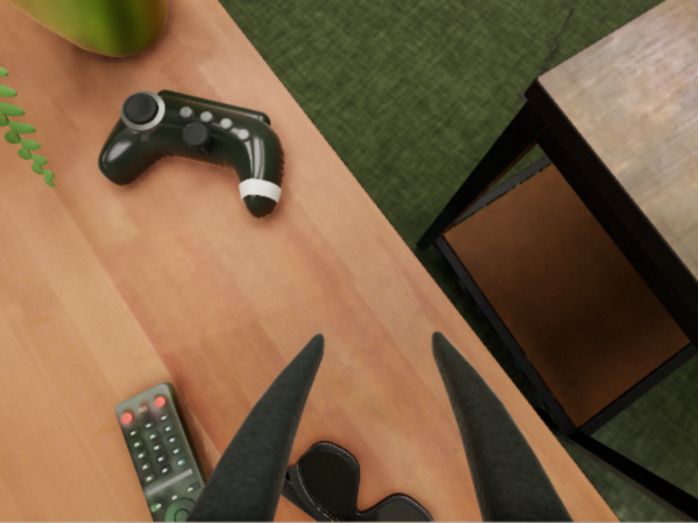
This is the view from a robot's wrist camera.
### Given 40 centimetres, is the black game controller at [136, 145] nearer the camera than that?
yes

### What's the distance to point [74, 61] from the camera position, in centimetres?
I'd estimate 32.6 centimetres.

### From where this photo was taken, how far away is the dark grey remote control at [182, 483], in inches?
The dark grey remote control at [182, 483] sits about 9.5 inches away.

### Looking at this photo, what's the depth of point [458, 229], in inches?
I'd say 23.3 inches.

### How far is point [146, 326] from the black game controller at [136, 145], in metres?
About 0.158 metres, straight-line.

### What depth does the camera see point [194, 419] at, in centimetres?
About 26.6 centimetres.

